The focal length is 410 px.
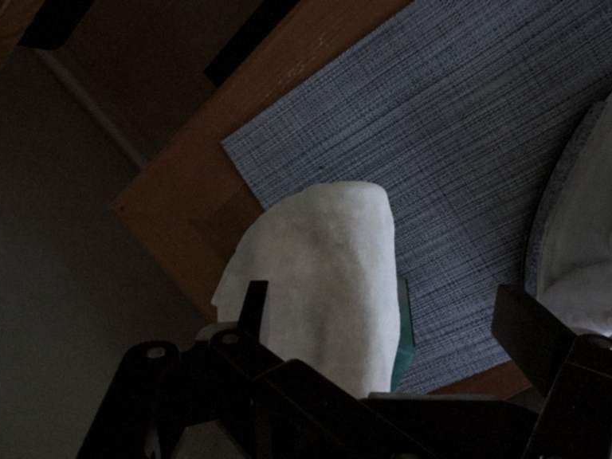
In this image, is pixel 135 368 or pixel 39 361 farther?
pixel 39 361

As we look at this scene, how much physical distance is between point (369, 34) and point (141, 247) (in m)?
0.69

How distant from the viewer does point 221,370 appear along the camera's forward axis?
4.22 inches

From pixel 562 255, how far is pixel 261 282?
0.938 feet

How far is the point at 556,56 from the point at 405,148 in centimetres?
13.4

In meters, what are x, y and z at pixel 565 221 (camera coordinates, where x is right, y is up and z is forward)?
(0.203, 0.007, 0.329)

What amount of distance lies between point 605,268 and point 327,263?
0.21m

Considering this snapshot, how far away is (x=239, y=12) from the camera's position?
946 mm

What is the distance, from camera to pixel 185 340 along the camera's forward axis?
80.5 centimetres

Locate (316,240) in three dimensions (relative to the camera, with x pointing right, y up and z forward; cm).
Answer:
(0.6, -0.7, 26.1)

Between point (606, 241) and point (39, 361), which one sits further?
point (39, 361)

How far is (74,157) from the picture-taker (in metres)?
0.89

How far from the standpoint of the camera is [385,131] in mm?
372

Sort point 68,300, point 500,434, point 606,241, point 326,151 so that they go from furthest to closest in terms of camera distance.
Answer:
point 68,300
point 326,151
point 606,241
point 500,434

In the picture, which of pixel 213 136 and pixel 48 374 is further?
pixel 48 374

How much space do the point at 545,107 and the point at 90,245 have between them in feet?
2.45

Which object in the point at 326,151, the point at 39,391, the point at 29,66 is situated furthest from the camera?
the point at 29,66

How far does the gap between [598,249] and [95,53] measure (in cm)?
114.0

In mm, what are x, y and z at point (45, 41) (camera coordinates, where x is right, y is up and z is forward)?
(-238, 172, 369)

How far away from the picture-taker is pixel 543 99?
34.4 cm

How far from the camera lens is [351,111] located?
37.2 cm

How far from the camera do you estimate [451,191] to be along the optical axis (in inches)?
14.82

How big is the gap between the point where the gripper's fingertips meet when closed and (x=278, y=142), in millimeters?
250

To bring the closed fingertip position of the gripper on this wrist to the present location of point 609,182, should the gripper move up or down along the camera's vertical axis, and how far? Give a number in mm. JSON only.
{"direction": "up", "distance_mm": 59}

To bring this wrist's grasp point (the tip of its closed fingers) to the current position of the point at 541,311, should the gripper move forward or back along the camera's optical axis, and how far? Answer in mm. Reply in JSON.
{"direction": "back", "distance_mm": 36}

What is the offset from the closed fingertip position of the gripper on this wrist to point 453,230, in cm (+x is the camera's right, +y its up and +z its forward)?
(10.7, 2.4, 21.5)

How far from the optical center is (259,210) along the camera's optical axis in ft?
1.37
